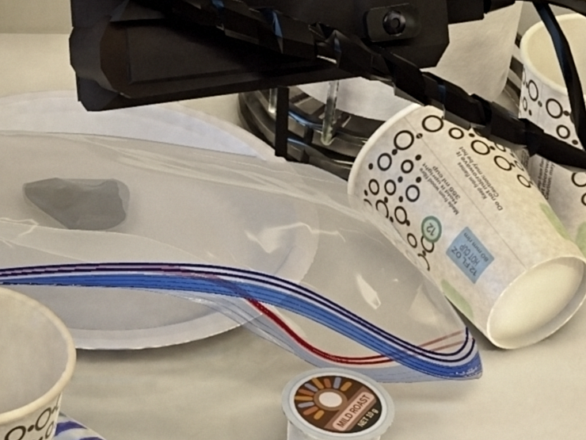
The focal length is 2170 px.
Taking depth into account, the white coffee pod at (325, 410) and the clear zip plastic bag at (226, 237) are 9.4cm apart.
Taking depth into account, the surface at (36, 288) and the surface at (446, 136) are 21.9cm apart.
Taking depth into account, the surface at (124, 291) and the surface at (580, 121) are 39.5cm apart.
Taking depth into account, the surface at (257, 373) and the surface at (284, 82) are 36.3cm apart.
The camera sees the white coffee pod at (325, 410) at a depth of 96.2cm.
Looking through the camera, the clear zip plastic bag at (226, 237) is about 99.2cm away.
